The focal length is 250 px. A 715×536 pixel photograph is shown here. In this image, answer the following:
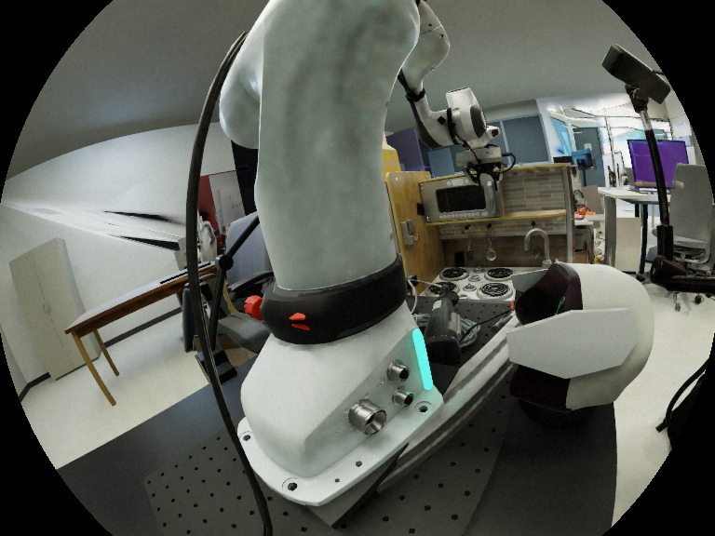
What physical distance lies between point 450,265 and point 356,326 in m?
1.067

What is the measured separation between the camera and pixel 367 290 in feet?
0.564

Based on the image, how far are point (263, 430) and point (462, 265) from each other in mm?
1110

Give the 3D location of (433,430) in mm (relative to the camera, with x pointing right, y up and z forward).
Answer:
(66, -142, 180)

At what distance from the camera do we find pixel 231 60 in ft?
0.483

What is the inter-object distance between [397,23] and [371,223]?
138 millimetres

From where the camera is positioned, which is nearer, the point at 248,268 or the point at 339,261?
the point at 339,261

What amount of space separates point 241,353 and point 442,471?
32.39 inches

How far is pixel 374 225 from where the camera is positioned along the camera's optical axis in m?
0.178

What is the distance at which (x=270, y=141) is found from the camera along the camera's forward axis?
0.465 feet

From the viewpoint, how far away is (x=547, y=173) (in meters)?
0.714

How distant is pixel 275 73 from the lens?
4.51 inches

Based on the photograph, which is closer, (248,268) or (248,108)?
(248,108)

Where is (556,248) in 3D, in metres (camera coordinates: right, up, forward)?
(0.817, 0.078, 0.801)

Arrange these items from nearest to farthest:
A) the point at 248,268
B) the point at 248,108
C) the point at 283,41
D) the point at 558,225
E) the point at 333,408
the point at 283,41
the point at 333,408
the point at 248,108
the point at 558,225
the point at 248,268

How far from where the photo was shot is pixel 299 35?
0.096 m

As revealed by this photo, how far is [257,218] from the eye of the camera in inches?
21.17
